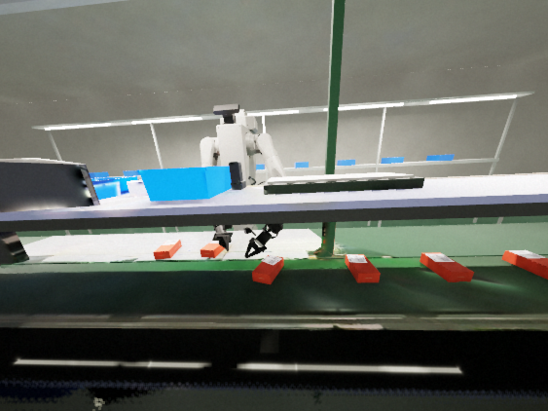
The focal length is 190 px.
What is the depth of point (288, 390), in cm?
44.0
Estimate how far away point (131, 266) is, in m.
1.065
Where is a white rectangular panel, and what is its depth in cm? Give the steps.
Location: (349, 178)
Edge pixels: (268, 180), (412, 174)
Size in pixels = √((412 - 268)² + (180 - 174)²) = 144 px
True size ≈ 50.1 cm
Depth = focal length × true size / size in pixels = 190 × 50.1 / 144 = 66.1 cm
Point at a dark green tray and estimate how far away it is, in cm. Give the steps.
Location: (369, 184)
Edge pixels: (263, 186), (423, 184)
Size in pixels = √((423 - 263)² + (186 - 184)²) = 160 px
True size ≈ 53.6 cm
Depth = focal length × true size / size in pixels = 190 × 53.6 / 160 = 63.6 cm
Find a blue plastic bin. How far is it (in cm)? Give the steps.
Location: (156, 179)
Edge pixels: (183, 167), (185, 199)
Size in pixels = √((185 - 183)² + (199 - 167)²) = 32 px
True size ≈ 10.3 cm
Depth = focal length × true size / size in pixels = 190 × 10.3 / 32 = 61.2 cm
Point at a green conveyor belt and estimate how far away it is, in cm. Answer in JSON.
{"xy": [535, 297], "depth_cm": 69.1}
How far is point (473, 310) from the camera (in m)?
0.650
